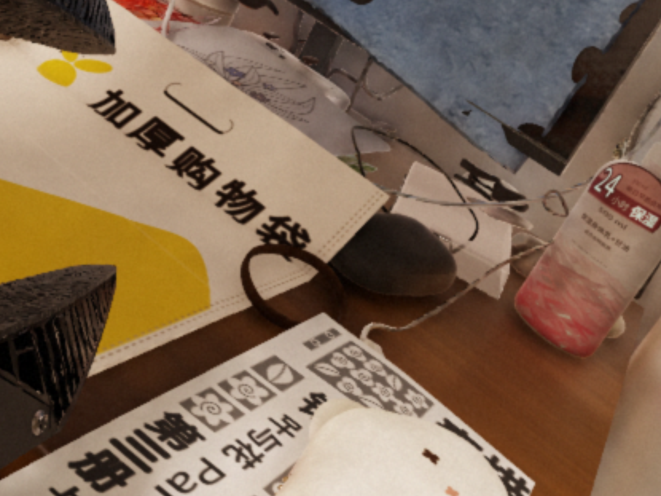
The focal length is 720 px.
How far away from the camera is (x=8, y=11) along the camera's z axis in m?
0.150

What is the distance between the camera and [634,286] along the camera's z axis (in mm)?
470

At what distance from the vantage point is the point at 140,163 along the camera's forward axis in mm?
433

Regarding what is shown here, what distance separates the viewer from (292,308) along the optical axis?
14.97 inches

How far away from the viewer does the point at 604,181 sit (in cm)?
46.1

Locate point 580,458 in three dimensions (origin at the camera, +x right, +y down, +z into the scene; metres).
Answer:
(0.137, 0.112, 0.387)

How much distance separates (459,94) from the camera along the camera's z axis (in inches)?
23.26

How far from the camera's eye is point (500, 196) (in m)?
0.599

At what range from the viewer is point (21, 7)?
0.479 ft

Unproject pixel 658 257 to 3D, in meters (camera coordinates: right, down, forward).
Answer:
(0.221, 0.005, 0.463)
